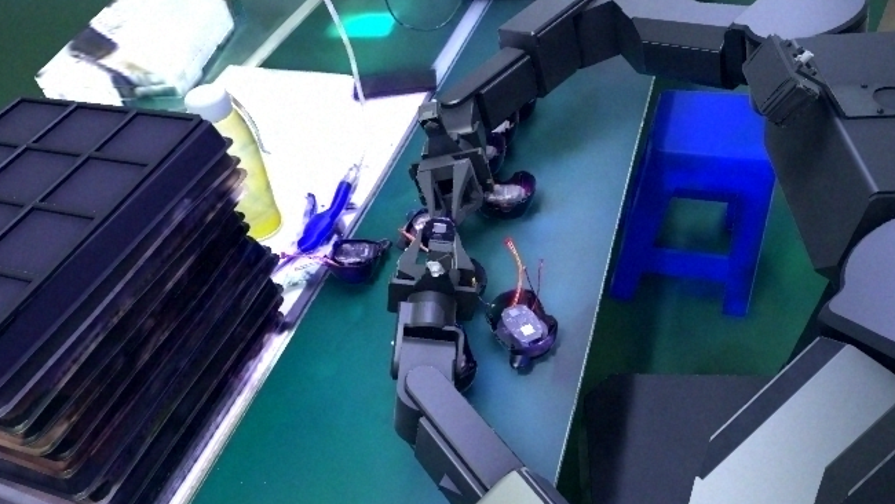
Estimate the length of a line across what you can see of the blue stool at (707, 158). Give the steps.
Real span ≈ 48.3 cm
Endpoints: (682, 276), (722, 92)
Span in pixels = √((722 − 682)² + (276 − 92)²) = 188 px
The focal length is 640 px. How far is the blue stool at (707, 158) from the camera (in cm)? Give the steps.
Depth = focal length × real span / span in pixels = 640 × 48.3 / 188 = 164.4 cm
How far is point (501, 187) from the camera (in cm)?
101.5
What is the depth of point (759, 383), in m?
1.360
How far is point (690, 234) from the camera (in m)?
2.022
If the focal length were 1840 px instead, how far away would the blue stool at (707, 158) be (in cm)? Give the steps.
Depth = focal length × real span / span in pixels = 1840 × 48.3 / 188 = 472.7 cm
